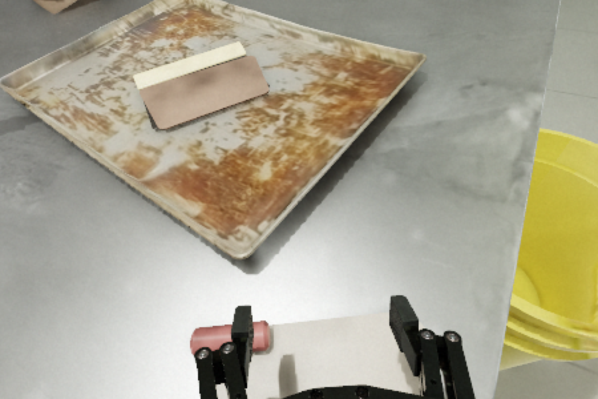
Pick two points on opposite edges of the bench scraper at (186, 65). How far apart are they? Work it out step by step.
True size ~ 14.9 cm
Edge pixels: (135, 82), (244, 48)
Size in the image = sqrt((244 - 135)**2 + (82 - 48)**2) = 114 px
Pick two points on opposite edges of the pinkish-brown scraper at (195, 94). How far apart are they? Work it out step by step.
True size ~ 14.4 cm
Edge pixels: (149, 110), (261, 73)
Size in the image = sqrt((261 - 149)**2 + (110 - 73)**2) = 118 px
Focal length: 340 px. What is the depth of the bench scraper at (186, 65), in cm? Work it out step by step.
Distance = focal length * true size / size in the image = 340 * 14.9 / 114 = 44.4 cm
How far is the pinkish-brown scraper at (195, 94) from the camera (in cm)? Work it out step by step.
Distance = focal length * true size / size in the image = 340 * 14.4 / 118 = 41.5 cm
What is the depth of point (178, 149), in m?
0.362
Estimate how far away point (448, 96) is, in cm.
38.3
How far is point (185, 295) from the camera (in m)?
0.261
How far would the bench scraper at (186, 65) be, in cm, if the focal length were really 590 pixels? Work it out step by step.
Distance = focal length * true size / size in the image = 590 * 14.9 / 114 = 77.1 cm
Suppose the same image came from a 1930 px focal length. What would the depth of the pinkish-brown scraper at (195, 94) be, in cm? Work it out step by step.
Distance = focal length * true size / size in the image = 1930 * 14.4 / 118 = 235.5 cm
